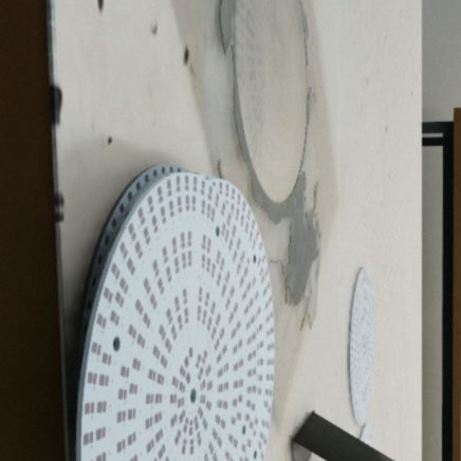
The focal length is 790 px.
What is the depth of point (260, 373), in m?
0.304
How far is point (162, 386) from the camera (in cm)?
20.7
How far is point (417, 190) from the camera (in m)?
1.112
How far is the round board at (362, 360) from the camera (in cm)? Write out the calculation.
Physical size ≈ 12.7 cm
Edge pixels: (362, 267), (362, 424)
Apparent size = 424 - 267 = 157 px
Distance = focal length * physical size / apparent size = 790 * 12.7 / 157 = 63.9 cm
